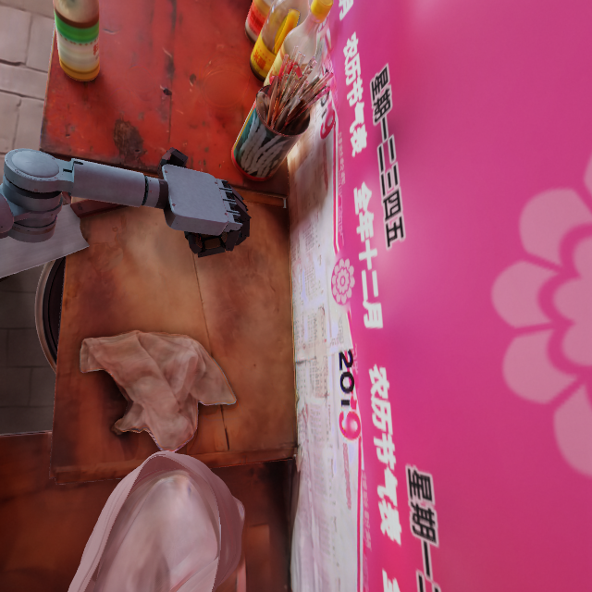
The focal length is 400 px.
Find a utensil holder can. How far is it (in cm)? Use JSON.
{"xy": [254, 152], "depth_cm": 74.2}
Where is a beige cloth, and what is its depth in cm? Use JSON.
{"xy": [146, 376], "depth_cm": 63.4}
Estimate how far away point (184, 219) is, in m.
0.574
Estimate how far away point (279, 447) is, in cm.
72.7
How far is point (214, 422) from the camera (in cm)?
69.2
